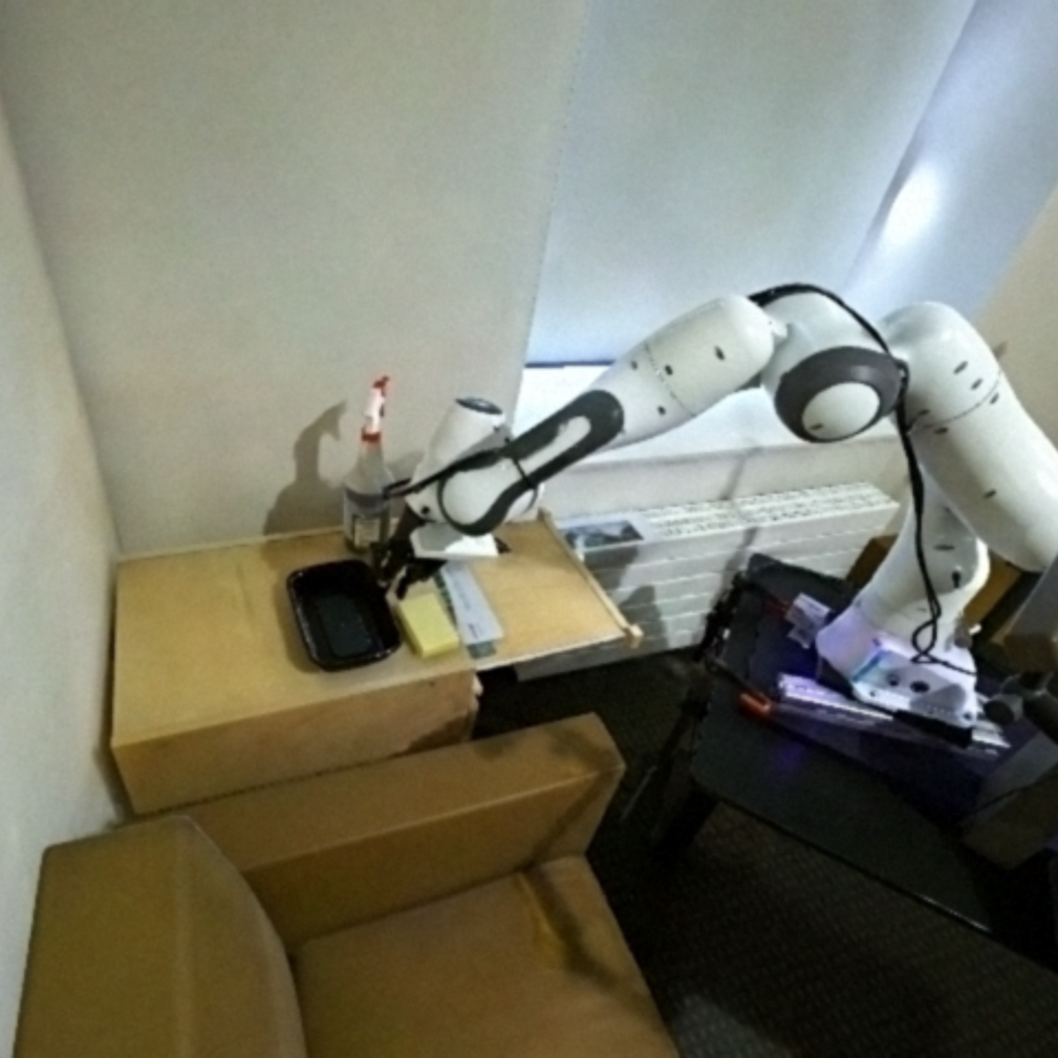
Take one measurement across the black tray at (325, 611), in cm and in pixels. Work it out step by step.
Actual size ≈ 15.2 cm
Edge pixels: (298, 629), (387, 599)
Apparent size = √((387 - 298)² + (629 - 599)²) = 94 px
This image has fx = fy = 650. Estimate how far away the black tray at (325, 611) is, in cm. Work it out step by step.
Distance from the camera = focal length × actual size / apparent size = 650 × 15.2 / 94 = 105.1 cm
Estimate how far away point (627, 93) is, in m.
1.390
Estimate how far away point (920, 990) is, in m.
1.405
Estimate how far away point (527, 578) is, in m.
1.256
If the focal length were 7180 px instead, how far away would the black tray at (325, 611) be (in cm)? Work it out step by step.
Distance from the camera = focal length × actual size / apparent size = 7180 × 15.2 / 94 = 1161.0 cm
